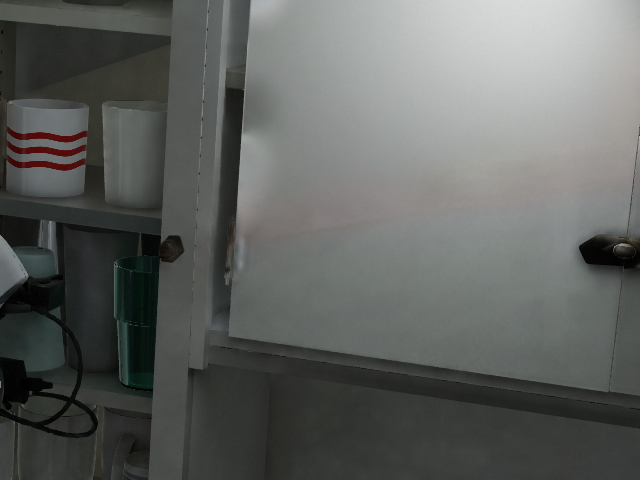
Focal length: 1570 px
Question: Please report the distance between the lens and the spot at pixel 449,429. [m] Round it.
Answer: Close to 2.0 m.

Question: how far away is the spot at pixel 319,449 from the camera in this shot
[m] Round it.
Answer: Roughly 2.0 m.

Question: which one closer to camera, the spot at pixel 336,170 or the spot at pixel 346,430?
Answer: The spot at pixel 336,170, I think.

Question: what is distance of the spot at pixel 46,107 to the camera
[m] Round it.
Answer: Around 1.8 m.

Question: Please estimate how far the spot at pixel 319,449 lies from the spot at pixel 46,107. [m] Round it.
Answer: Roughly 0.6 m.

